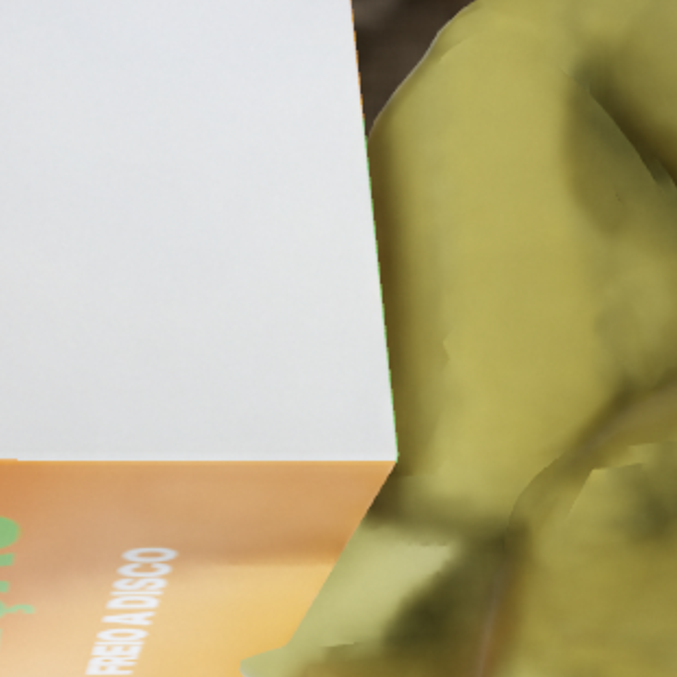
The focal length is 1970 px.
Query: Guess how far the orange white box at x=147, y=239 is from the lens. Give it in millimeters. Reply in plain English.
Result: The range from the camera to the orange white box at x=147, y=239 is 157 mm.
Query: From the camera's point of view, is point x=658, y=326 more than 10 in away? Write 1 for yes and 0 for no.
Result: 0
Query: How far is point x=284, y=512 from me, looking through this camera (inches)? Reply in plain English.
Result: In camera coordinates, point x=284, y=512 has a depth of 6.3 in.
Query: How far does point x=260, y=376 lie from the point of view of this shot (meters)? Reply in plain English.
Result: Looking through the camera, point x=260, y=376 is about 0.153 m away.
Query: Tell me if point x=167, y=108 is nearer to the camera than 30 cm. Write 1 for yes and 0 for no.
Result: 1
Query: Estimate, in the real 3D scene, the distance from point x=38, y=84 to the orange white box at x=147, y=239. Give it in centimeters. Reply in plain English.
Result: The 3D distance between point x=38, y=84 and the orange white box at x=147, y=239 comes to 1.7 cm.
